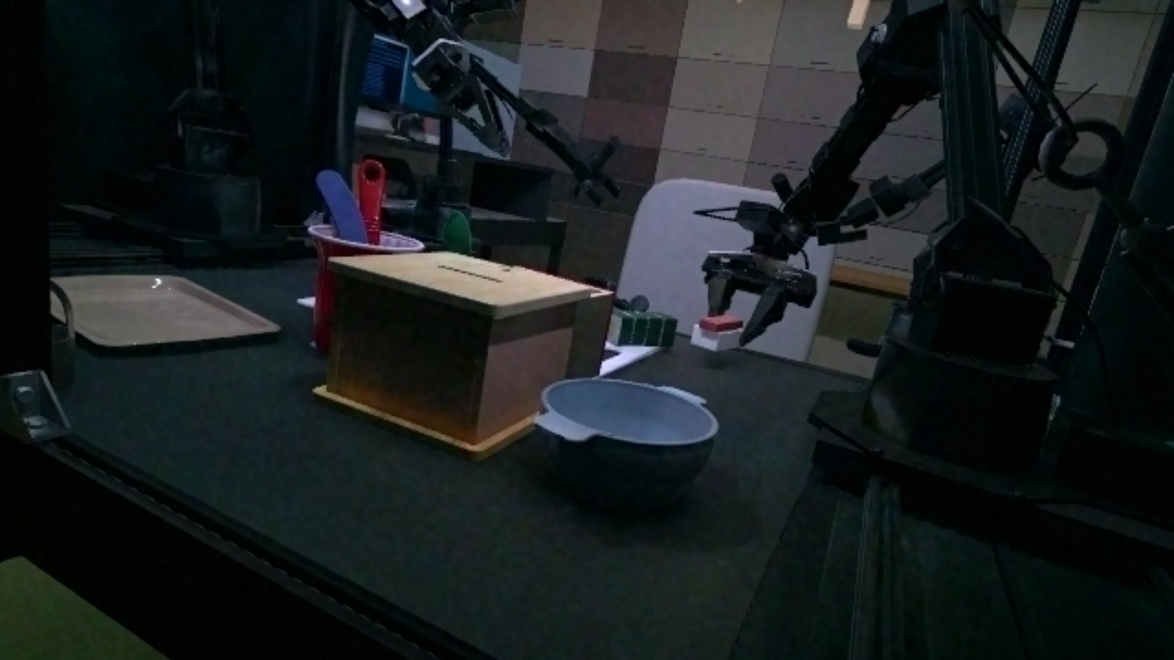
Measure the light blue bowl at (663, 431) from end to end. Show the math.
Actual span ~ 10.8 cm
Edges: (539, 433), (708, 456)
Span in the image = sqrt((708 - 539)**2 + (456 - 433)**2) = 171 px
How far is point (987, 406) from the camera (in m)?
0.468
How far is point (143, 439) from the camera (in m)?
0.387
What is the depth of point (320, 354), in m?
0.588
